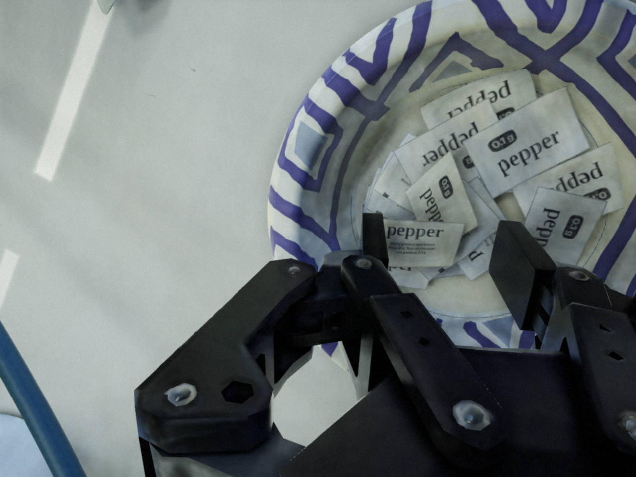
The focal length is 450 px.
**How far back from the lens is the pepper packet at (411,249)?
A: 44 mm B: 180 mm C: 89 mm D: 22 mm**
B

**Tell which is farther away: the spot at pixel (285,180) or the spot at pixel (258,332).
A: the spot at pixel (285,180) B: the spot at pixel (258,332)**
A

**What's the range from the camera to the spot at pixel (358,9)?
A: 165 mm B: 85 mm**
A

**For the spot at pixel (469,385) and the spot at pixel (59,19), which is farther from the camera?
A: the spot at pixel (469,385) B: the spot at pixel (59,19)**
B

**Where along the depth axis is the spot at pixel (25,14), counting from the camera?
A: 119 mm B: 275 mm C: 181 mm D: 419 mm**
C

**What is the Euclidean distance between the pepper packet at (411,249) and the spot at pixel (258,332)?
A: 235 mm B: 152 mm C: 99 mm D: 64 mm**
C

